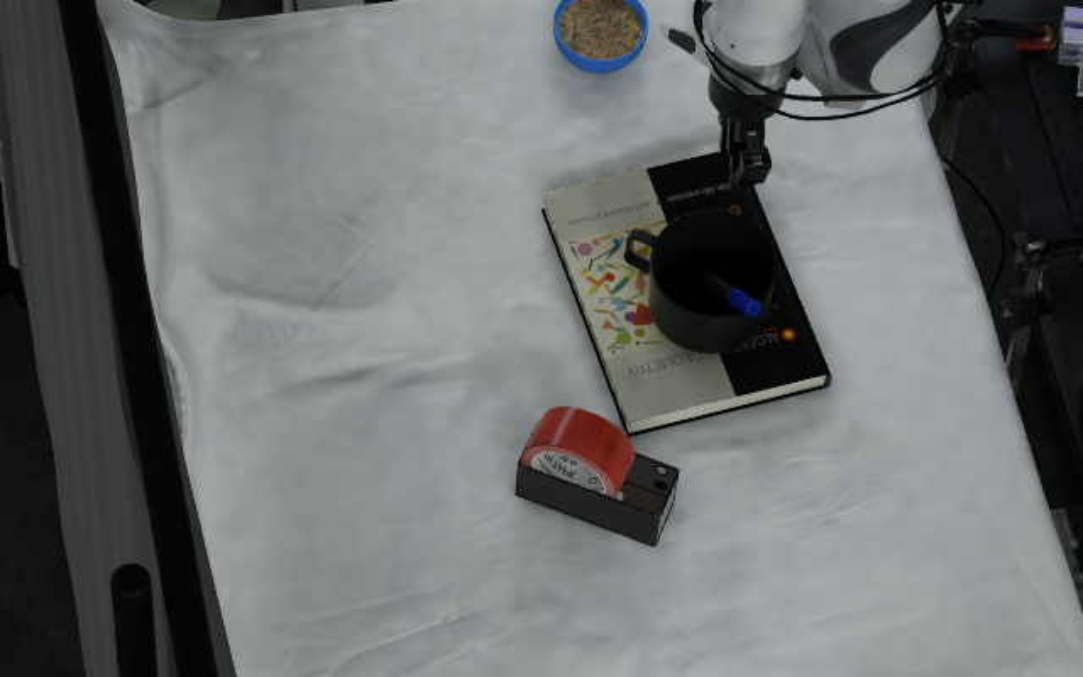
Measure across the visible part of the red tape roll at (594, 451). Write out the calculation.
Physical span ≈ 9.9 cm
Edges: (534, 430), (631, 465)
Span in the image = √((631 - 534)² + (465 - 430)²) = 103 px
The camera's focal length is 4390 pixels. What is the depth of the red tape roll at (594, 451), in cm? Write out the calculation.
Depth = focal length × physical span / span in the image = 4390 × 9.9 / 103 = 422.0 cm
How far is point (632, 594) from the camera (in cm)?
424.6
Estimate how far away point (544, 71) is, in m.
4.555
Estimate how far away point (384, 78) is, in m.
4.537
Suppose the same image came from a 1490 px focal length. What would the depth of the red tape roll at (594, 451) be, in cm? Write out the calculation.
Depth = focal length × physical span / span in the image = 1490 × 9.9 / 103 = 143.2 cm
